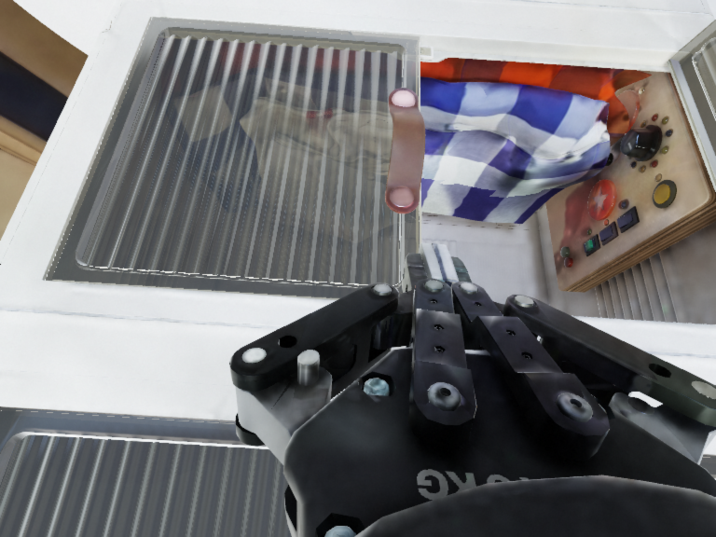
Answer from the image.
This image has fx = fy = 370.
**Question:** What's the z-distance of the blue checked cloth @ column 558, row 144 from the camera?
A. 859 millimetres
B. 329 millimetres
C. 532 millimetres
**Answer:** B

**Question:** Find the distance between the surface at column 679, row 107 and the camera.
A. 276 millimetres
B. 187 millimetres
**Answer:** A

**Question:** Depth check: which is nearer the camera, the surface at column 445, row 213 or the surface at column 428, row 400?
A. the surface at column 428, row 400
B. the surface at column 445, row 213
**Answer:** A

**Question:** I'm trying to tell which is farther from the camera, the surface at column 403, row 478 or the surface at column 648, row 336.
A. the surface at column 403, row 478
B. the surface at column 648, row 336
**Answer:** B

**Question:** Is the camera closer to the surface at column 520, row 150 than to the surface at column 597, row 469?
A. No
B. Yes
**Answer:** A

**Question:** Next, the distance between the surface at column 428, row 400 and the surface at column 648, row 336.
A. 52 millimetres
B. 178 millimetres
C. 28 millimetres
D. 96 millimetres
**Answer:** B

